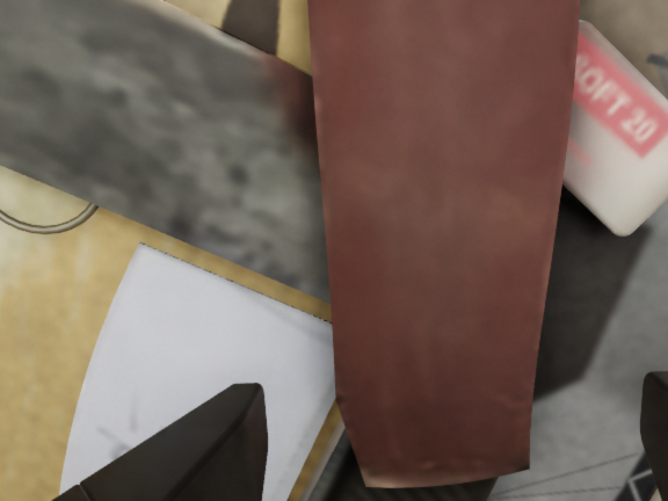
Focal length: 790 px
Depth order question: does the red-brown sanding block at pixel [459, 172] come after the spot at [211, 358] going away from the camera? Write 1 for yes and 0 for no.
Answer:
0
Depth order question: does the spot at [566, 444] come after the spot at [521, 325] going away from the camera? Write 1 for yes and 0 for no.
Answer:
1
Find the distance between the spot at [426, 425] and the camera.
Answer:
13.3 cm
